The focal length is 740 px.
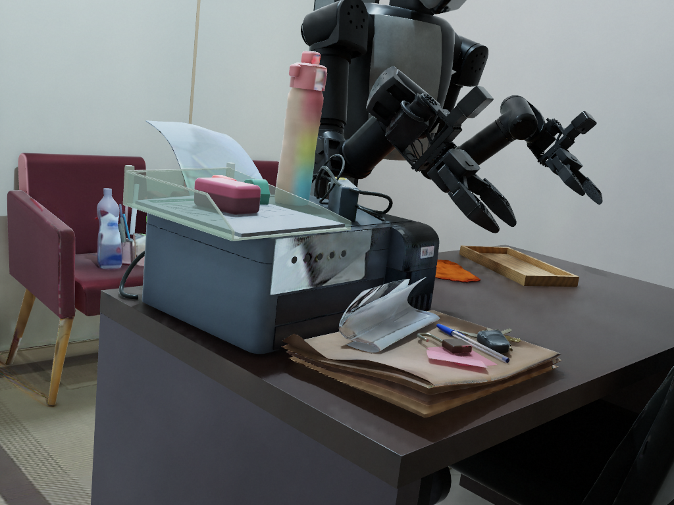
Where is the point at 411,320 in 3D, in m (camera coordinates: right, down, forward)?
(0.117, 0.106, 1.159)

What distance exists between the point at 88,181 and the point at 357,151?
1.770m

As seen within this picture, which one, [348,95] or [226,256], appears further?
[348,95]

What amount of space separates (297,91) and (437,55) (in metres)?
0.571

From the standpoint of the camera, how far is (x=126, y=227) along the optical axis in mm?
2737

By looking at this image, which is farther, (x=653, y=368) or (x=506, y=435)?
(x=653, y=368)

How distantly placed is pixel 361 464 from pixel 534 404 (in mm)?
290

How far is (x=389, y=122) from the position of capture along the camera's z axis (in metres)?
1.307

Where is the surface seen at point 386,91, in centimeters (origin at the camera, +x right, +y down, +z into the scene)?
(8.6, -27.9, 128.0)

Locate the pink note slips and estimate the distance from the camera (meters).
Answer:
(443, 356), 1.035 meters

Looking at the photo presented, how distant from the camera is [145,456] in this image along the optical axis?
1230mm

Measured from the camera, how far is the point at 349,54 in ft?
5.232

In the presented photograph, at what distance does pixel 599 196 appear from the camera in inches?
74.71

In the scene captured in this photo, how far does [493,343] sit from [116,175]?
2.218 m

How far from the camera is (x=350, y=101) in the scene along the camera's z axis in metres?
1.718

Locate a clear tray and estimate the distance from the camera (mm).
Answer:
[169,196], 1060 mm

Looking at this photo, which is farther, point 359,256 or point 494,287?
point 494,287

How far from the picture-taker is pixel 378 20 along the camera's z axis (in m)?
1.640

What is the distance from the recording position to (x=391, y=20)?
164.2cm

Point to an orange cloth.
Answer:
(447, 269)
